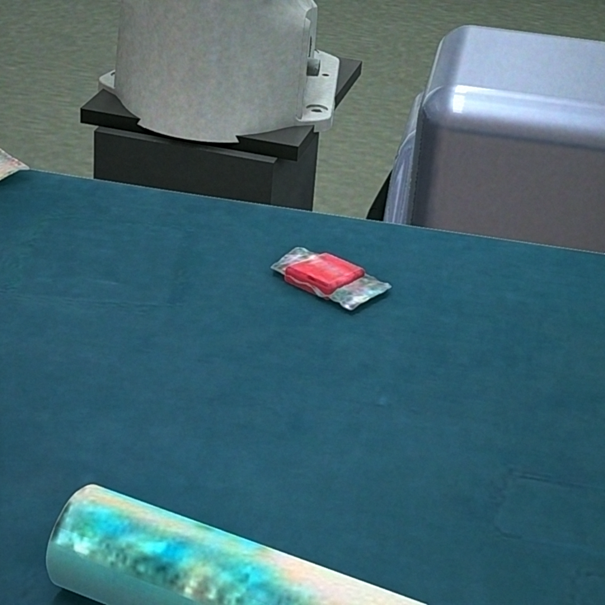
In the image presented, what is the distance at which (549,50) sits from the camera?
1.26 metres

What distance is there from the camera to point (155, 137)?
1119mm

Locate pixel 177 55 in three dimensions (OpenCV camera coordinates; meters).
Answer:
(-0.091, -0.179, 1.088)

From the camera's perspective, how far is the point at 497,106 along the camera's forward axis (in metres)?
1.16

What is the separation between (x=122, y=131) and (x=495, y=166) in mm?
290

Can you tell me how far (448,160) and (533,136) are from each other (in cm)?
6.9

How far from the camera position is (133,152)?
112.1 cm

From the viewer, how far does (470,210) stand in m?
1.19

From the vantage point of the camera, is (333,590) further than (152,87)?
No

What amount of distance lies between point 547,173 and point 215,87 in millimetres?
270

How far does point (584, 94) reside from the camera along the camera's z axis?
1.18m

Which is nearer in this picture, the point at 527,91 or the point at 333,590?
the point at 333,590

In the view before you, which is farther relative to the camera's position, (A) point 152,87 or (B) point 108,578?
(A) point 152,87

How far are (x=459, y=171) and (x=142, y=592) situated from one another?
62.8 centimetres

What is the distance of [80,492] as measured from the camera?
2.120ft

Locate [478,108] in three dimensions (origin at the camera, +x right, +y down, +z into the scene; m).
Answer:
(0.136, -0.150, 1.159)

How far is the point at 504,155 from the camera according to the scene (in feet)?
3.82
